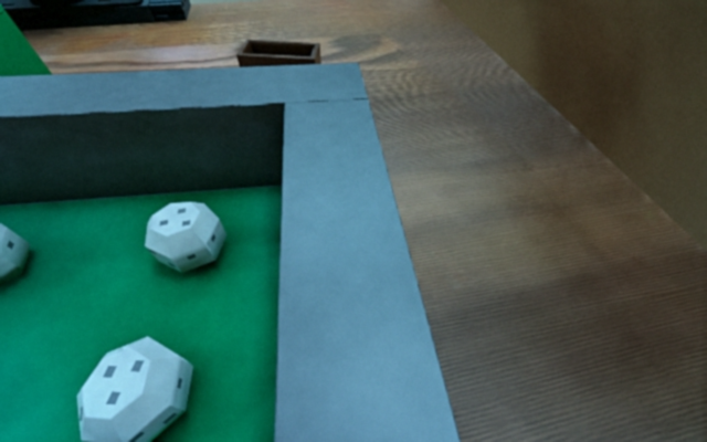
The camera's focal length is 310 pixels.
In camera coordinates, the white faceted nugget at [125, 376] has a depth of 6.9 cm.
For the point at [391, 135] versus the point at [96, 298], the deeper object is the point at [391, 135].
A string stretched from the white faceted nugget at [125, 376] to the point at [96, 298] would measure 4.5 cm.
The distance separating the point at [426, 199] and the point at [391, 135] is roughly 8.0 cm.
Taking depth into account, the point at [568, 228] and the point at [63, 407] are 27.0 cm apart.
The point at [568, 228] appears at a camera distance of 22.1 cm.
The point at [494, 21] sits 38.4 cm from the camera.
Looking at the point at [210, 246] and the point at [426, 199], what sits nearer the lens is the point at [210, 246].
